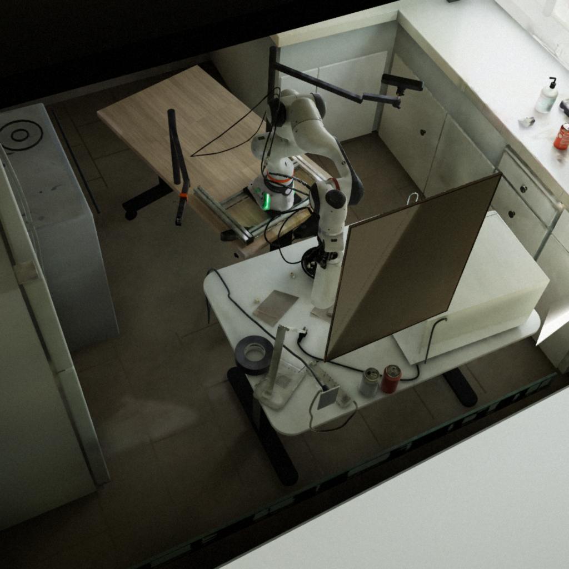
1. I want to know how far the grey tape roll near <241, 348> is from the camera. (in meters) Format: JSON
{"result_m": 2.81}
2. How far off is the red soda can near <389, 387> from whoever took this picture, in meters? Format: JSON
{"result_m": 2.74}
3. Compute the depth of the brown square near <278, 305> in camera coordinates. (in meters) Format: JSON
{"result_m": 3.00}
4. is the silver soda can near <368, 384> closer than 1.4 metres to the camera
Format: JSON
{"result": false}
